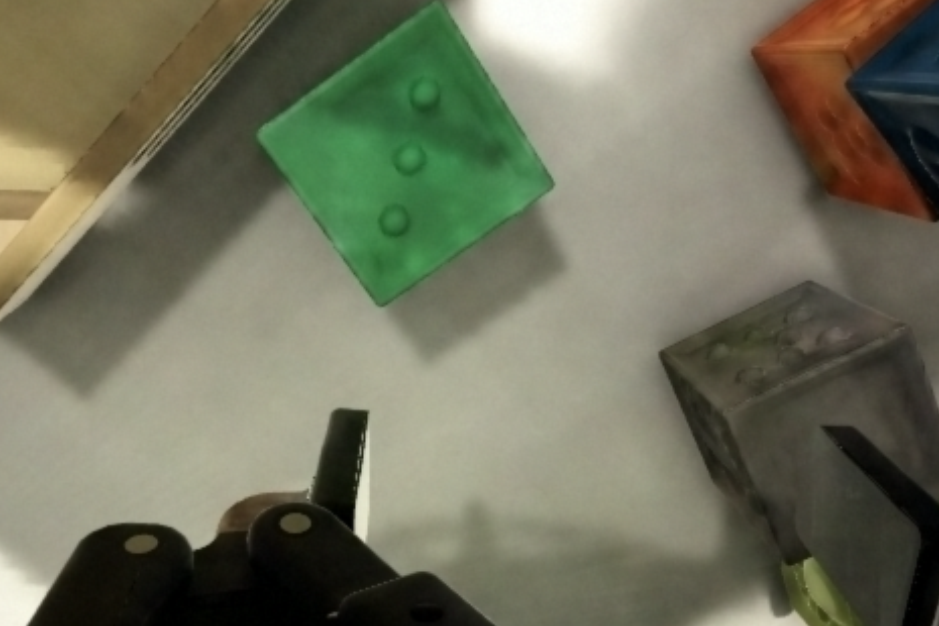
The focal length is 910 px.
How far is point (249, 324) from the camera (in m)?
0.288
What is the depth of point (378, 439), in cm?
30.2
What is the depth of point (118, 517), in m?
0.306
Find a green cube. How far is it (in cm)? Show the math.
Location: (392, 154)
Opposite edges: (316, 221), (497, 91)
Size in the image = √((497 - 316)² + (221 - 91)²) = 223 px
Actual size ≈ 5.4 cm
Distance = focal length × actual size / size in the image = 910 × 5.4 / 223 = 22.0 cm
